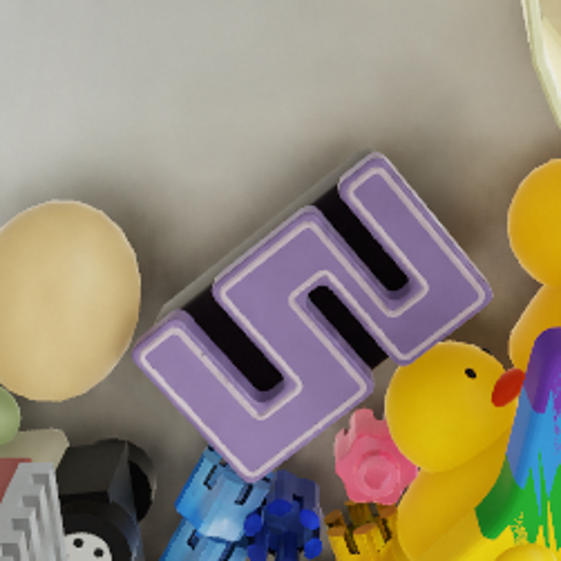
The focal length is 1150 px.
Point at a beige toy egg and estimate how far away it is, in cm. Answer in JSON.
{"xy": [52, 293], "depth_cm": 23.2}
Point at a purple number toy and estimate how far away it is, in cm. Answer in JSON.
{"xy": [282, 305], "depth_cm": 23.9}
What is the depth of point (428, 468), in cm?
25.8
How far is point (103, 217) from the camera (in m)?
0.246
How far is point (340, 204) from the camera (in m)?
0.241
